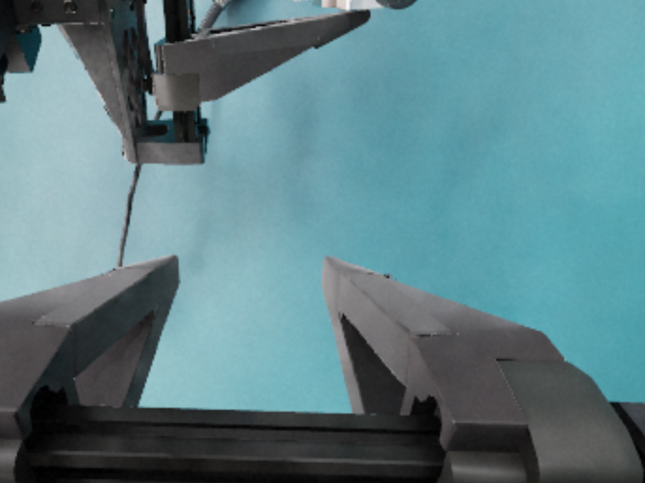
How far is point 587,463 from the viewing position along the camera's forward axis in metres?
0.08

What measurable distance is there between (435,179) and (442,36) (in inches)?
3.22

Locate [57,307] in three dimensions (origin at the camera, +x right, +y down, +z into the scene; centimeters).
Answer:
(-5.3, 1.3, 9.2)

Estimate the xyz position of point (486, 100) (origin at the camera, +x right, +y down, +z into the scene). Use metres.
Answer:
(0.088, -0.080, 0.314)

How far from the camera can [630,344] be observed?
0.32 meters

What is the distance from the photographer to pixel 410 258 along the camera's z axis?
332 mm

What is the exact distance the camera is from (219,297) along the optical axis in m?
0.35

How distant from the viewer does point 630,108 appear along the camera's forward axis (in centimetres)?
30.6

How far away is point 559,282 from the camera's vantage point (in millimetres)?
323

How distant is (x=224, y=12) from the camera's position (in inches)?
12.81

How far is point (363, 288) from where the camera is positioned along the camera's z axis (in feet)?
0.41

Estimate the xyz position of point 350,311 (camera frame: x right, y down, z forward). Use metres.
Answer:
(0.005, 0.018, 0.133)

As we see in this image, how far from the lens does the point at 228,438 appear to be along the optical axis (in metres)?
0.08

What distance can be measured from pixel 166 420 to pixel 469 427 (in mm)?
47
